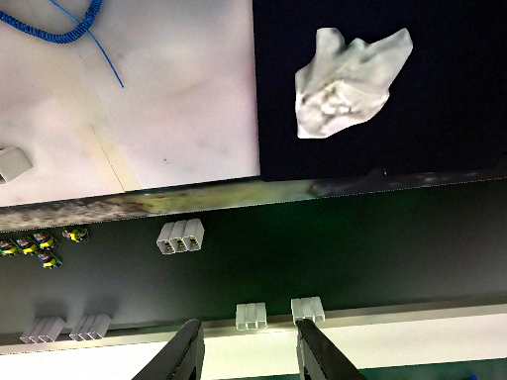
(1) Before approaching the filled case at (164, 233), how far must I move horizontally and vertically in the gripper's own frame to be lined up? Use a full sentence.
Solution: Aligning the claw with the filled case at (164, 233) in the end effector's frame takes 16.3 cm left and 10.9 cm down.
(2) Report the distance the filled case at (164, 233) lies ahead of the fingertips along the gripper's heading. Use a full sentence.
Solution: The forward distance from the fingertips along the gripper's axis to the filled case at (164, 233) is 33.5 cm.
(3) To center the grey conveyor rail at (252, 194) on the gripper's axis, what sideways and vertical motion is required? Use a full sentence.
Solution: The alignment correction needed for the grey conveyor rail at (252, 194) in the gripper frame is 0.2 cm left and 3.2 cm down.
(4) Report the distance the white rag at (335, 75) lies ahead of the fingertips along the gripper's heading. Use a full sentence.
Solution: The forward distance from the fingertips along the gripper's axis to the white rag at (335, 75) is 24.9 cm.
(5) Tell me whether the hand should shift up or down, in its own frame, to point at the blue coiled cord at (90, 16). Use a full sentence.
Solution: In the gripper's frame, pointing straight at the blue coiled cord at (90, 16) requires the gripper to move up.
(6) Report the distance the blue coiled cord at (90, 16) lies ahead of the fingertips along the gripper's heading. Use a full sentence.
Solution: The forward distance from the fingertips along the gripper's axis to the blue coiled cord at (90, 16) is 22.7 cm.
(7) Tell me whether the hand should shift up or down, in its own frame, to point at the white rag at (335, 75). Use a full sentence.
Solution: To aim directly at the white rag at (335, 75), the end effector must shift, in its own frame, up.
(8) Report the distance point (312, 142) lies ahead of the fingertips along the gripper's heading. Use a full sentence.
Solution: The forward distance from the fingertips along the gripper's axis to point (312, 142) is 28.6 cm.
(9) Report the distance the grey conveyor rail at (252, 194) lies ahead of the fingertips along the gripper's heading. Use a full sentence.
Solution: The forward distance from the fingertips along the gripper's axis to the grey conveyor rail at (252, 194) is 32.2 cm.
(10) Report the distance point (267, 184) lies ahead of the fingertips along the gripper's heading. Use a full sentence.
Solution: The forward distance from the fingertips along the gripper's axis to point (267, 184) is 31.5 cm.
